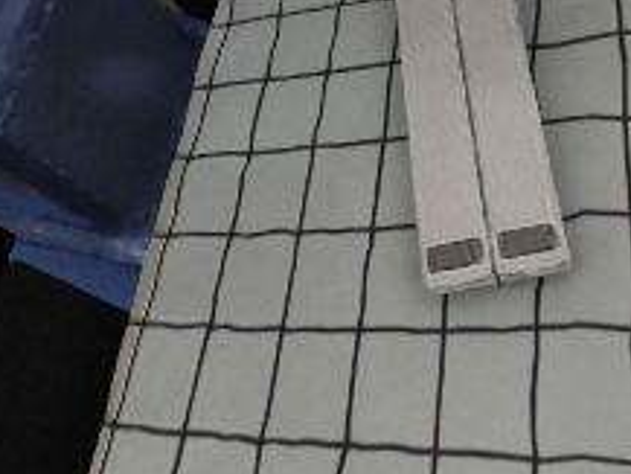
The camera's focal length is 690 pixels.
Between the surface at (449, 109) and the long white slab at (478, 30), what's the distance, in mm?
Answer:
44
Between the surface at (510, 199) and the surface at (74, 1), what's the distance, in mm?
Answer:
376
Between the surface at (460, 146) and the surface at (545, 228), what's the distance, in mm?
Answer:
55
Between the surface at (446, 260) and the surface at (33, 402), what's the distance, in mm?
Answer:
266
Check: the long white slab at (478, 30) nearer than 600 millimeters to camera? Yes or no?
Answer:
yes
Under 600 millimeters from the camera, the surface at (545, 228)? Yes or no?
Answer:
yes
